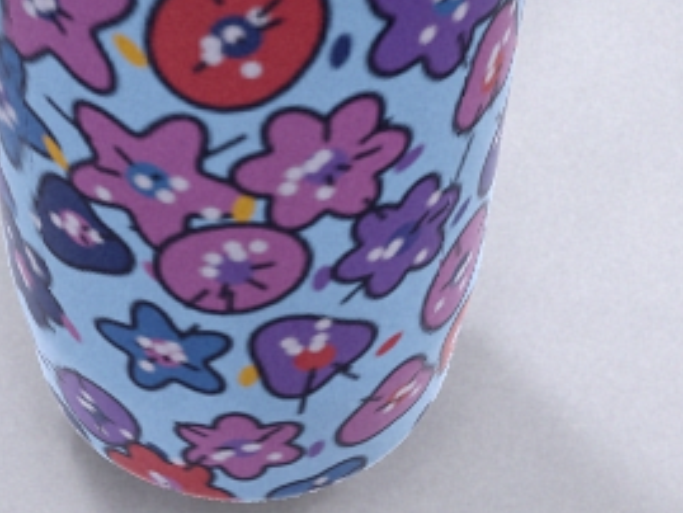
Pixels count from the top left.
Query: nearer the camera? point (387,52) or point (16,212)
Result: Point (387,52).
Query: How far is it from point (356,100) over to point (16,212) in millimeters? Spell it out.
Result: Fifty-seven millimetres.
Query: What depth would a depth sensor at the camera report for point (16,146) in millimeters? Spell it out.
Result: One hundred fifty-seven millimetres.
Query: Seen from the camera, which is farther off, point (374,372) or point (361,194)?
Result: Point (374,372).
